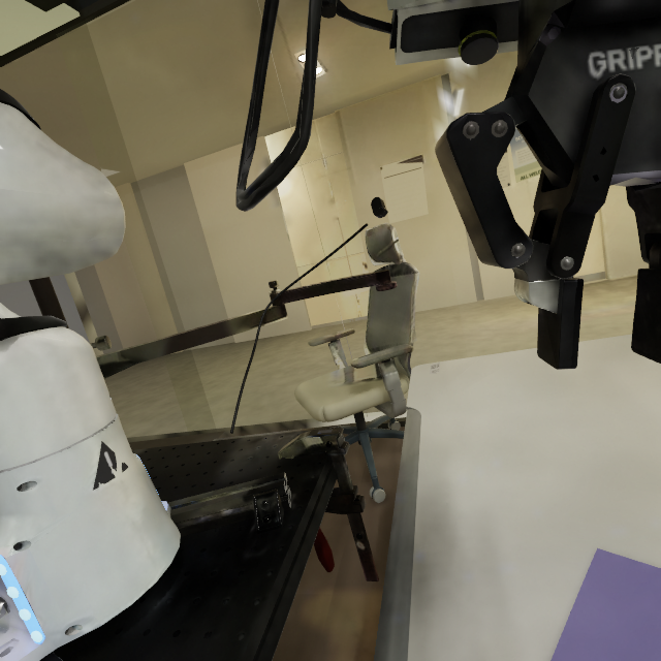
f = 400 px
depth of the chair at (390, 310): 204 cm
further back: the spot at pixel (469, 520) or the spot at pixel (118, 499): the spot at pixel (469, 520)
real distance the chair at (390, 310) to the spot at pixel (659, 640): 175 cm
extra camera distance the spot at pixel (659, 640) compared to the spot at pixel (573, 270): 18 cm
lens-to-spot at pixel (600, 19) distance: 13 cm
